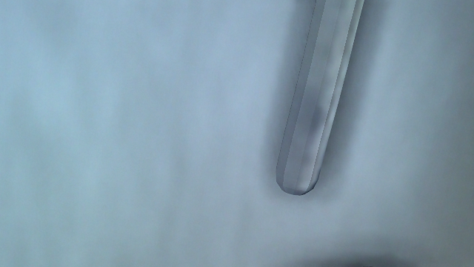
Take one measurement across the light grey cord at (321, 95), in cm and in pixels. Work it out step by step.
Actual span ≈ 1.2 cm
Edges: (295, 89), (339, 100)
Span in pixels = √((339 − 295)² + (100 − 89)²) = 45 px
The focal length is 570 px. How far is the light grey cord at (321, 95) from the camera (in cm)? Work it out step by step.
Distance = focal length × actual span ÷ span in pixels = 570 × 1.2 ÷ 45 = 15.2 cm
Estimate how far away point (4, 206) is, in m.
0.18
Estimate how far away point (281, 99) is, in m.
0.16
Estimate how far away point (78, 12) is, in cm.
16.9
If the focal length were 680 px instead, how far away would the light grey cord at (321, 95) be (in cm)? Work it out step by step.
Distance = focal length × actual span ÷ span in pixels = 680 × 1.2 ÷ 45 = 18.1 cm
